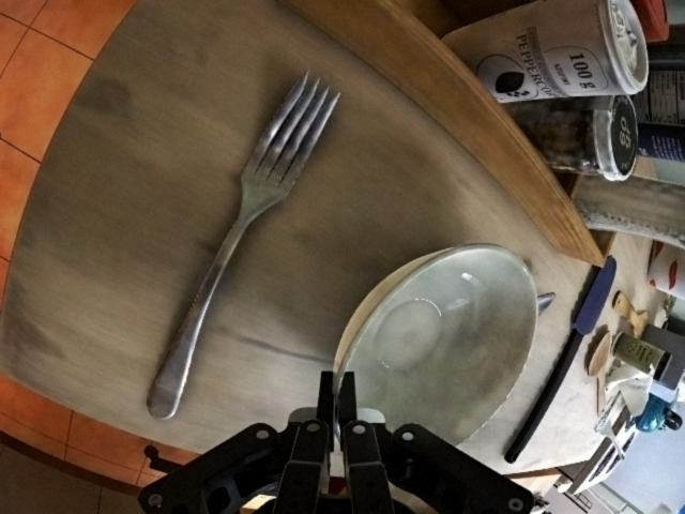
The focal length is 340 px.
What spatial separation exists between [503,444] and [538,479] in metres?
0.295

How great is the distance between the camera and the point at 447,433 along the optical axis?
20.2 cm

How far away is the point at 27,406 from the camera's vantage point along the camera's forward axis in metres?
0.855

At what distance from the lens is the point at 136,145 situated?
0.440ft

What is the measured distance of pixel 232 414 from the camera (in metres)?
0.191

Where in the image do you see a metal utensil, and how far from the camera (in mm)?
(256, 194), 160 mm

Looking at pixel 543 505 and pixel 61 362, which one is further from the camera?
pixel 543 505

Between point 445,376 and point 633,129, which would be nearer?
point 633,129

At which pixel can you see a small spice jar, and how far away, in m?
[624,347], 0.406 m

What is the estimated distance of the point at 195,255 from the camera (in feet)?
0.524

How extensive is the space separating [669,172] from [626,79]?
0.494 meters

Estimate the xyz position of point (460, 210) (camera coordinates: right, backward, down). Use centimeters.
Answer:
(8.0, -21.7, -3.1)

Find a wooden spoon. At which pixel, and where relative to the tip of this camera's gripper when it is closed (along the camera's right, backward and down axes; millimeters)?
(594,359), offset (378, -227, 86)

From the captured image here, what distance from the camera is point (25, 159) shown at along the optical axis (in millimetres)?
706

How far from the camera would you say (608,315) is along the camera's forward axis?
38.3 cm

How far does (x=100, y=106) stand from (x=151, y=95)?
27 millimetres

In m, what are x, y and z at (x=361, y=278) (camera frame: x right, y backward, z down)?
(0.011, -0.200, 0.013)

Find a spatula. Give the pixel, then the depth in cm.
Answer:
(588, 321), 32.7 cm

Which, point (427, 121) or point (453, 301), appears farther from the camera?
point (453, 301)

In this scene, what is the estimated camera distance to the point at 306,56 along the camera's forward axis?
0.503 feet
